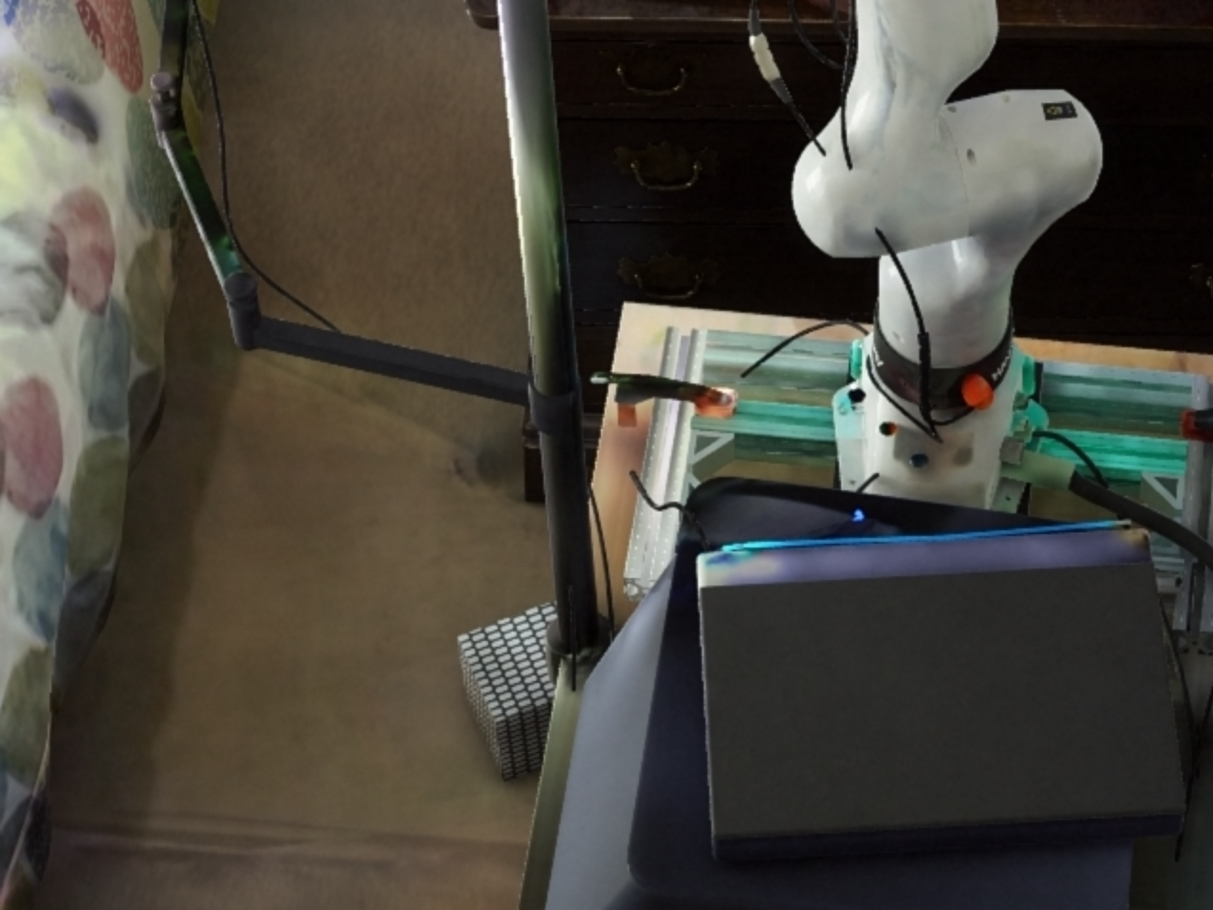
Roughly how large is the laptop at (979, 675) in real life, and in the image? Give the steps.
Real span ≈ 36.4 cm
Edge pixels: (703, 691), (1167, 665)
Span in the image = √((1167 - 703)² + (691 - 665)²) = 465 px
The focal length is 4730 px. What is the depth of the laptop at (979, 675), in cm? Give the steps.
Depth = focal length × real span / span in the image = 4730 × 36.4 / 465 = 370.3 cm
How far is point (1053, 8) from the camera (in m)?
4.413
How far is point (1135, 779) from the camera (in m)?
3.654
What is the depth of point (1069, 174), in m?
3.844
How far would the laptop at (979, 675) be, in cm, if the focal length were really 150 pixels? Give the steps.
Depth = focal length × real span / span in the image = 150 × 36.4 / 465 = 11.7 cm
